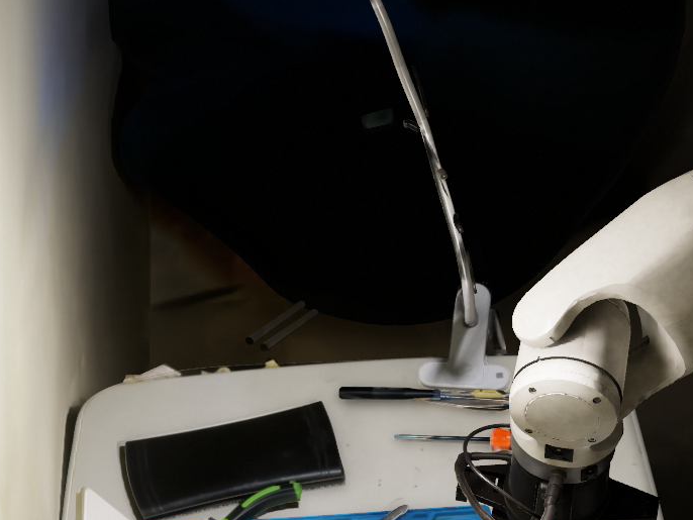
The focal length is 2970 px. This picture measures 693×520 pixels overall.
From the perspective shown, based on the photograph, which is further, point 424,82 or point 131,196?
point 131,196

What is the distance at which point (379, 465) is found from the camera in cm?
239.1

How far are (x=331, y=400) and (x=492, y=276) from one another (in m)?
0.437

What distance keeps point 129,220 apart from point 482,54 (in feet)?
1.529

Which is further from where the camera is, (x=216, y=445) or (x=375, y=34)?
(x=375, y=34)

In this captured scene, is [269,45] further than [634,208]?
Yes

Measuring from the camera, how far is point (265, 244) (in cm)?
286.8

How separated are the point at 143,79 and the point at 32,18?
113.6 centimetres

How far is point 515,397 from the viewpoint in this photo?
2.009m

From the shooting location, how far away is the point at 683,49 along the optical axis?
3676mm

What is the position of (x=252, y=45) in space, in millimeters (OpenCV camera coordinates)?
(-96, -217, 3003)

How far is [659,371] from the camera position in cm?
206.1

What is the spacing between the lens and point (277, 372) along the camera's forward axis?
246.1cm

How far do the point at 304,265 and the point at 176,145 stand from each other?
0.196 meters

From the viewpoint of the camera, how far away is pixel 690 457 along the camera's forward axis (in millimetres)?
3255

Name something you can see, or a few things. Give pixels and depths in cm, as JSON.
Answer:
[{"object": "thin screwdriver", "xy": [368, 391], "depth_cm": 242.9}]

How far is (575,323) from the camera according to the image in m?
2.018

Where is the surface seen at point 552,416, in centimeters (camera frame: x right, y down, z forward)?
(14.0, 10.6, 201.2)
